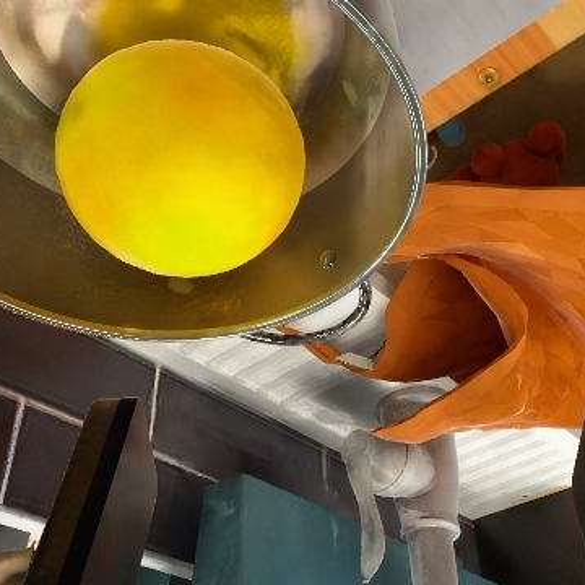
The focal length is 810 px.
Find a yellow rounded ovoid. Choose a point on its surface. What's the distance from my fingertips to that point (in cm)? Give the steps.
Where the fingertips would meet: at (364, 401), depth ≈ 13.5 cm
Yellow rounded ovoid: at (160, 145), depth ≈ 19.1 cm
Ahead = object depth - fingertip depth = 19.1 - 13.5 = 5.6 cm
Right of the fingertips ≈ -4.7 cm
Down from the fingertips ≈ -5.3 cm
Distance = sqrt(ahead^2 + right^2 + down^2) = sqrt(5.6^2 + (-4.7)^2 + (-5.3)^2) = 9.0 cm
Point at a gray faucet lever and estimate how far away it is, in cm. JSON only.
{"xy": [384, 476], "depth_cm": 39.2}
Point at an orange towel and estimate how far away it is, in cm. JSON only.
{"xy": [567, 290], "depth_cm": 33.1}
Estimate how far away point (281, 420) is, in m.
0.465
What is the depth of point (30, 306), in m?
0.221
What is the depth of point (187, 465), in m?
0.395
